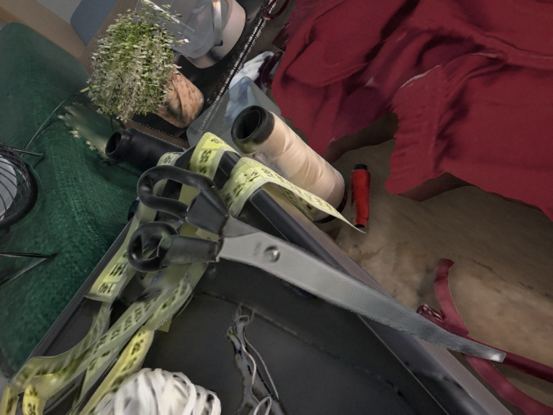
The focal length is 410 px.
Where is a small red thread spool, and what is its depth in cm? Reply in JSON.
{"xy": [357, 211], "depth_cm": 31.8}
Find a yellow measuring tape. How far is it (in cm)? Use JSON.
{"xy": [35, 370], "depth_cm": 25.6}
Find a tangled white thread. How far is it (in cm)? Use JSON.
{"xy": [259, 409], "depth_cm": 17.1}
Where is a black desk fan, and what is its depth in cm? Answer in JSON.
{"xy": [5, 225], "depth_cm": 32.4}
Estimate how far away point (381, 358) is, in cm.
15.0
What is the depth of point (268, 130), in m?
0.271
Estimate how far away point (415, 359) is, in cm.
13.6
